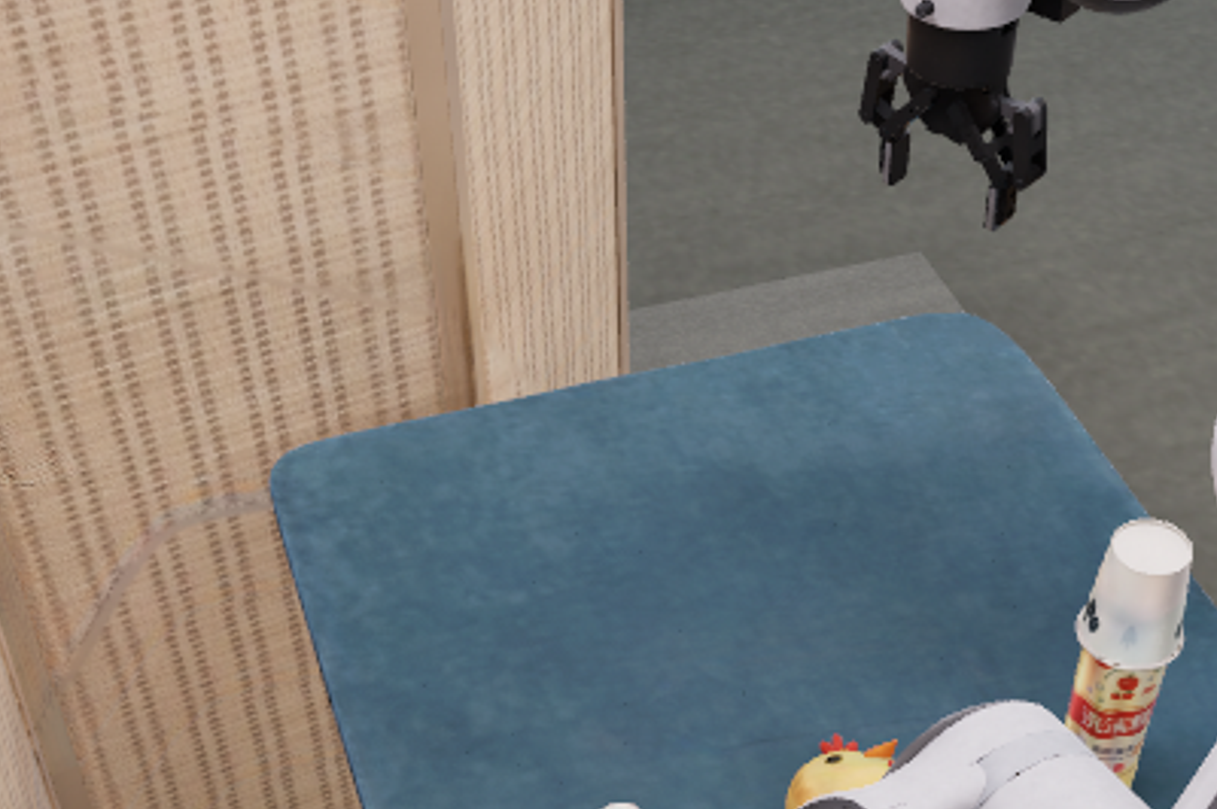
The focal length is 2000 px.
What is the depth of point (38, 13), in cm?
155.5
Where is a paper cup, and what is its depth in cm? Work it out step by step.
Pixel: (1112, 628)
Endpoints: (1126, 668), (1141, 520)
Apparent size = √((1141 − 1126)² + (668 − 520)²) = 149 px
Physical size ≈ 10.1 cm
Depth = focal length × physical size ÷ apparent size = 2000 × 10.1 ÷ 149 = 135.6 cm
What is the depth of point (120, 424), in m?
1.836
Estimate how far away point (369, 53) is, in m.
1.708
